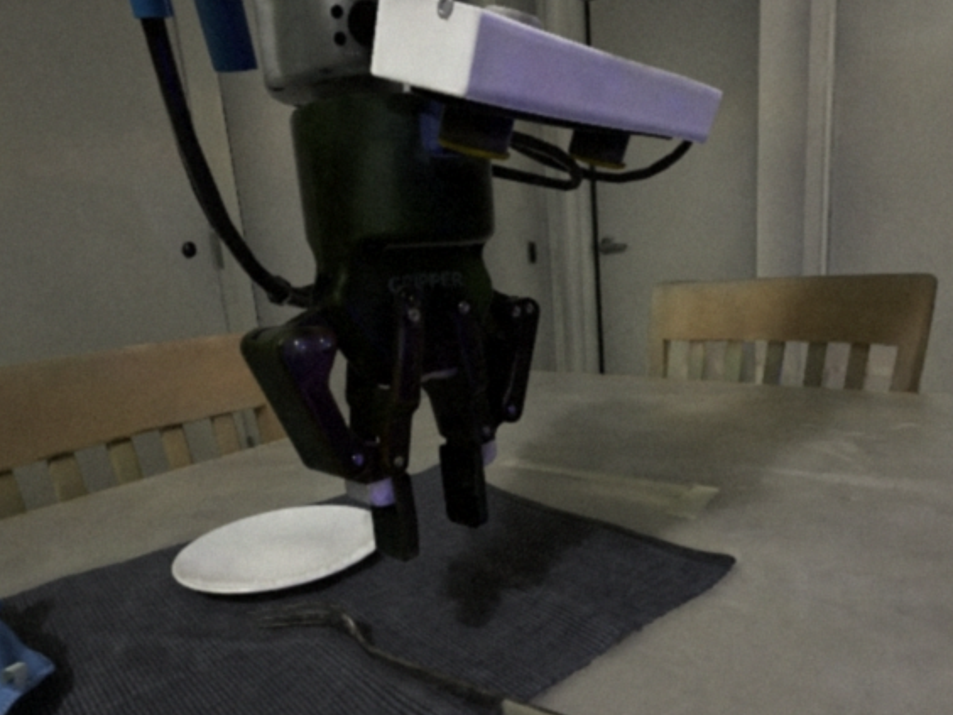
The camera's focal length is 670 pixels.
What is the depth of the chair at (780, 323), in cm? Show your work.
Actual size: about 41.1 cm
Edge pixels: (648, 316), (929, 333)
Size in pixels = sqrt((929 - 648)^2 + (333 - 316)^2) = 282 px
Depth = focal length * actual size / size in pixels = 670 * 41.1 / 282 = 97.6 cm
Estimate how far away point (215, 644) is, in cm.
36.1
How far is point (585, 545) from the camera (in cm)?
45.5
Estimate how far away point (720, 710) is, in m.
0.29
